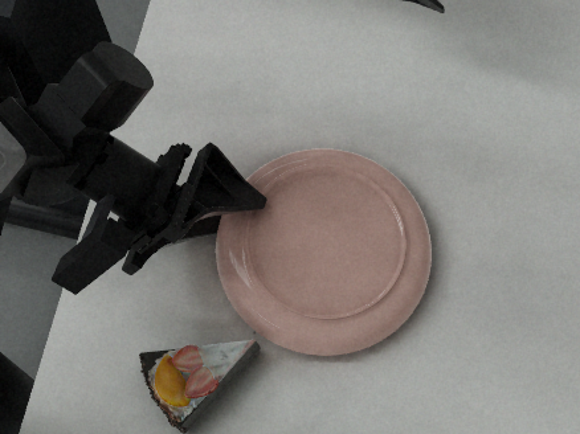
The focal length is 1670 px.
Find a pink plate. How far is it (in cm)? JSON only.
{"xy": [327, 252], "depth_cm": 151.6}
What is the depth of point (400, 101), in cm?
159.1
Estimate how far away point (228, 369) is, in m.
1.48
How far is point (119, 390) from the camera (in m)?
1.52
